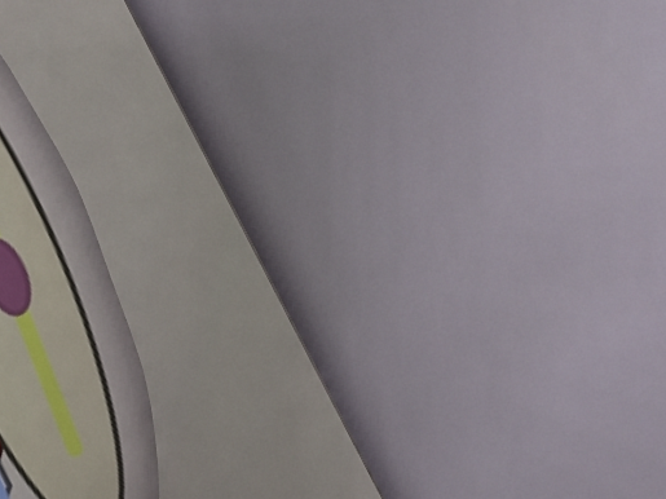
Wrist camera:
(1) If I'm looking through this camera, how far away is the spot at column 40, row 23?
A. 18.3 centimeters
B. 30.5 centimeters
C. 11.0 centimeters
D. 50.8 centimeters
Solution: C.
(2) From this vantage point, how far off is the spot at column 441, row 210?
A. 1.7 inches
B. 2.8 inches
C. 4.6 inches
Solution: C.
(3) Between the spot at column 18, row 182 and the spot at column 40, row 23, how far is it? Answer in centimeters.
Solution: 1.3 centimeters
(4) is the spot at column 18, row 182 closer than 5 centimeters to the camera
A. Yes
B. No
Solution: B.
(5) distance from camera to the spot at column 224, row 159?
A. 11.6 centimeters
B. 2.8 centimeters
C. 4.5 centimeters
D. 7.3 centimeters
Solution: A.
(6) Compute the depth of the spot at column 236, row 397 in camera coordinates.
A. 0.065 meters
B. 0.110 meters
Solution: B.
